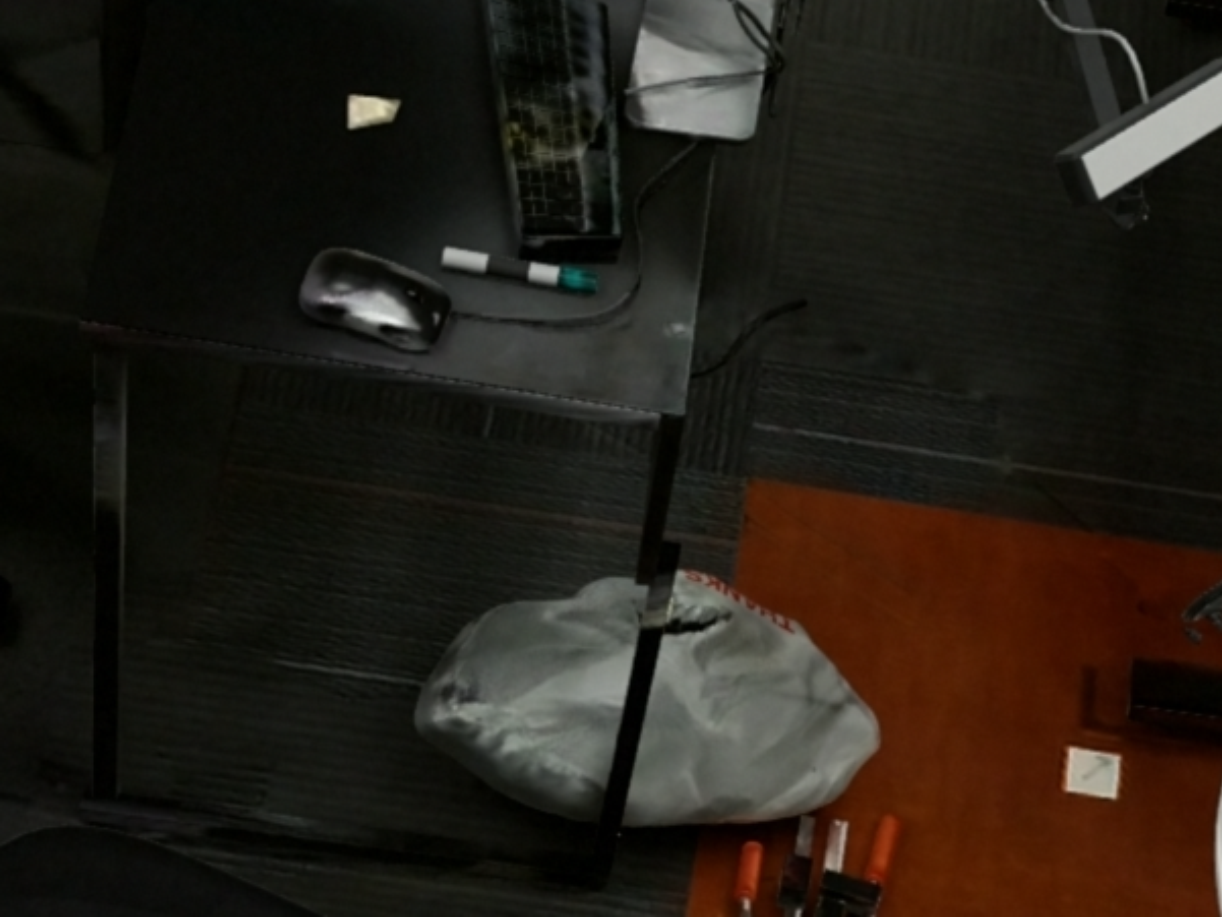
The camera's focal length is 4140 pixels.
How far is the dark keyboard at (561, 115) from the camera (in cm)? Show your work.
Physical size ≈ 9.6 cm
Endpoints: (498, 120), (615, 112)
Size in pixels = √((615 - 498)² + (120 - 112)²) = 117 px
Distance from the camera = focal length · physical size / size in pixels = 4140 · 9.6 / 117 = 339.7 cm
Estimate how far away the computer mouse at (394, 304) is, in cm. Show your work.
Physical size ≈ 11.7 cm
Endpoints: (305, 274), (447, 322)
Size in pixels = √((447 - 305)² + (322 - 274)²) = 150 px
Distance from the camera = focal length · physical size / size in pixels = 4140 · 11.7 / 150 = 322.9 cm
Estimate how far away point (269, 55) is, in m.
3.435
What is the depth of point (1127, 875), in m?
3.934
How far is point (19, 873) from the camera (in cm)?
324.2
